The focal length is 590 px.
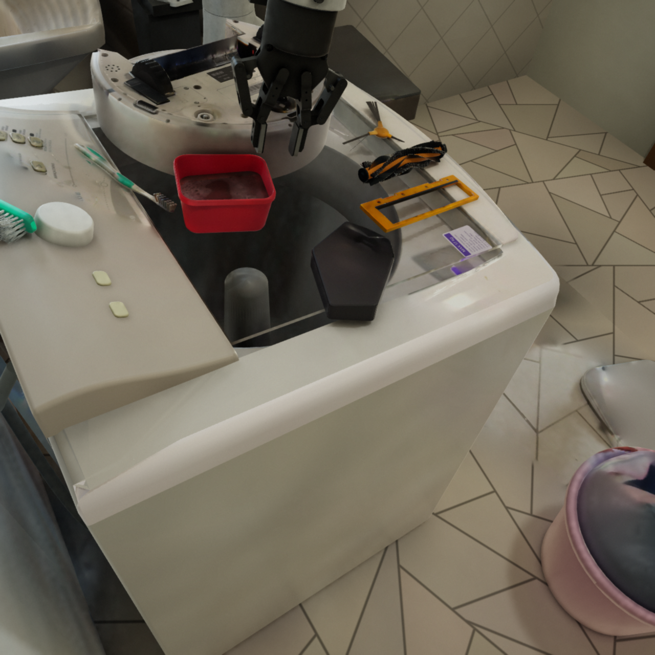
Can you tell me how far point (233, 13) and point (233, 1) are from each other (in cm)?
2.3

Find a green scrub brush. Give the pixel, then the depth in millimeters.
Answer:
[20, 219], 628 millimeters

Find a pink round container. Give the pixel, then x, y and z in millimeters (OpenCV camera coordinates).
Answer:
[620, 616], at (614, 605, 1240)

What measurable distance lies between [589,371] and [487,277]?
3.946 feet

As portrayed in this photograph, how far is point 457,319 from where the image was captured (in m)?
0.74

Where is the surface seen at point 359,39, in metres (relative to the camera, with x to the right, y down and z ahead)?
(0.100, -0.897, 1.843)

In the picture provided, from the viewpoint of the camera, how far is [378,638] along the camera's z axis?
1341 mm

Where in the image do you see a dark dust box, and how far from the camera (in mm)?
(346, 259), 719 mm

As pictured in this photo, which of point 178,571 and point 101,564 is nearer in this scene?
point 178,571

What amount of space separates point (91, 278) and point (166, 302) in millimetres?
82

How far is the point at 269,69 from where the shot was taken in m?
0.65

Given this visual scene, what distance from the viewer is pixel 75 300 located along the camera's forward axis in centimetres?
60.3

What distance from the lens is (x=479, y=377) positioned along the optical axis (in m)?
0.90

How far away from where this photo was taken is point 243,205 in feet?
2.37

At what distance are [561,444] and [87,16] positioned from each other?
1.62 metres

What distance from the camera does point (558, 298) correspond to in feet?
6.74

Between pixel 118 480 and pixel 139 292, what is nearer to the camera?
pixel 118 480

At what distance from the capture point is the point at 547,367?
1863 mm

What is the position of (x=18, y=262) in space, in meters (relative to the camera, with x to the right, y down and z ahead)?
(-0.322, -0.067, 0.617)

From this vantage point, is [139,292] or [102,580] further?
[102,580]
